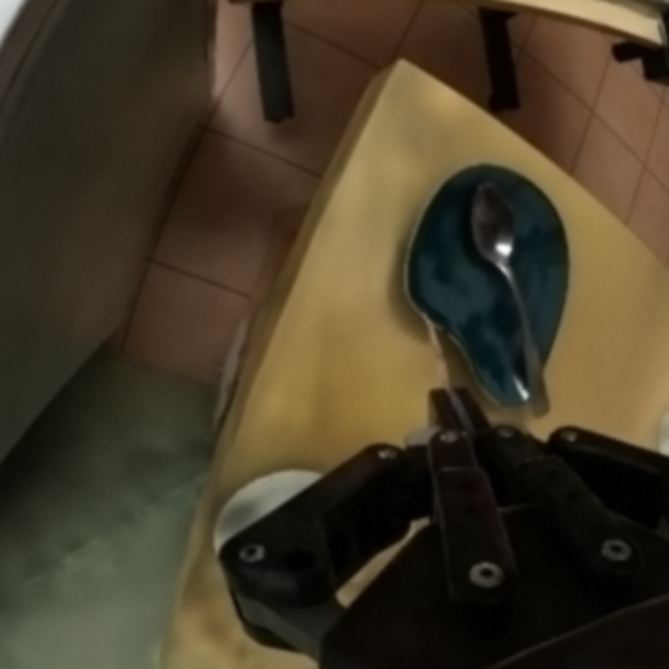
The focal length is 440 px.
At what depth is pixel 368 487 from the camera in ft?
0.335

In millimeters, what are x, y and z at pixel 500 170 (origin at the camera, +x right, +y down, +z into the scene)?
(91, -93, 225)

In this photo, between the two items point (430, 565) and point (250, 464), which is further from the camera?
point (250, 464)

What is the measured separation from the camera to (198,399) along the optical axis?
3.336 ft

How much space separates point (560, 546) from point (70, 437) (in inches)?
29.10

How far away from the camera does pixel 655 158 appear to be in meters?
1.375

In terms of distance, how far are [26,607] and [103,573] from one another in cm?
10.9

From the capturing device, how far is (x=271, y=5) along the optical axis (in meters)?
0.834

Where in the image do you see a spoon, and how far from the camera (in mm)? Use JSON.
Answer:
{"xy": [487, 225], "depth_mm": 242}

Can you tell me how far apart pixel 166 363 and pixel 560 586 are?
1.155 meters

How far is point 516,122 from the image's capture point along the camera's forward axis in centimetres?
119.5

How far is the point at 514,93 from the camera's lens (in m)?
1.068

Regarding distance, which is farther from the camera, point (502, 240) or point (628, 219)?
point (628, 219)

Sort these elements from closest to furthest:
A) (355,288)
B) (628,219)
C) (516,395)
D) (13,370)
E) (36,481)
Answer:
(355,288), (516,395), (13,370), (36,481), (628,219)

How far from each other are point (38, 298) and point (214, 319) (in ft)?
2.394

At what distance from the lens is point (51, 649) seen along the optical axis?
273 millimetres

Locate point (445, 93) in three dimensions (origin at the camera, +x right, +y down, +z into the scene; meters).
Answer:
(0.062, -0.142, 0.227)

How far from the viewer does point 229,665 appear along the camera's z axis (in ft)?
0.947
